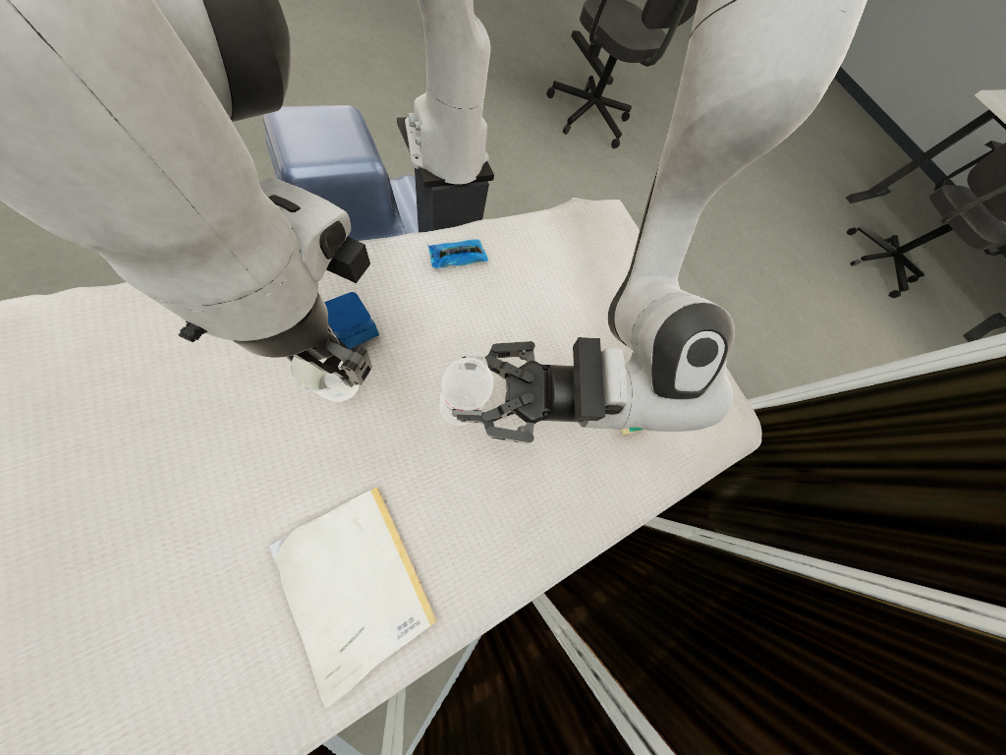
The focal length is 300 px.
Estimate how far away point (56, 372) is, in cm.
41.4
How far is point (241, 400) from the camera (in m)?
0.452
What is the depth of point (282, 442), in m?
0.445
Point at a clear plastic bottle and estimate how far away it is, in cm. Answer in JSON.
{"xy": [475, 385], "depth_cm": 32.8}
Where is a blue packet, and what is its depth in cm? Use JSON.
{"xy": [436, 254], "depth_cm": 58.4}
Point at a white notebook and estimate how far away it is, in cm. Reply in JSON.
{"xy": [348, 560], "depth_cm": 40.9}
